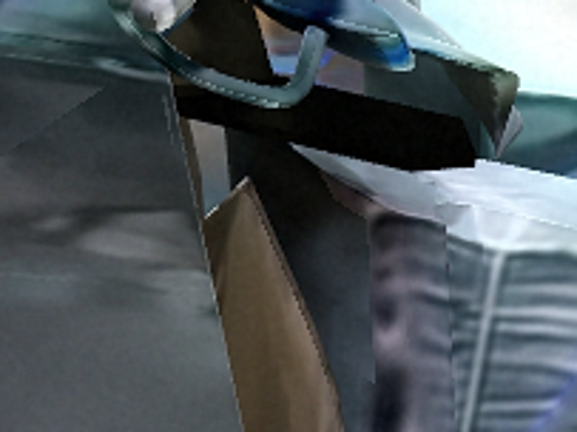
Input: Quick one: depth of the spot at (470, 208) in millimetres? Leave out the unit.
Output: 673
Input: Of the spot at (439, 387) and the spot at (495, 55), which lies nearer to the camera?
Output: spot at (439, 387)
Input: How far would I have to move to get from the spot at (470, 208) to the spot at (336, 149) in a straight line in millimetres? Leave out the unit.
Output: 56
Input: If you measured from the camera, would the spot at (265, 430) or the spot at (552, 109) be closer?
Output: spot at (265, 430)
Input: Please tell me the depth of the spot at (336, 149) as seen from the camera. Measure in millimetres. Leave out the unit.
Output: 637
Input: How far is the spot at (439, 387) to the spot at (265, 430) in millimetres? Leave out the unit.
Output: 79
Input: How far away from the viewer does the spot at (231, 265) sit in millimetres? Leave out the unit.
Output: 636
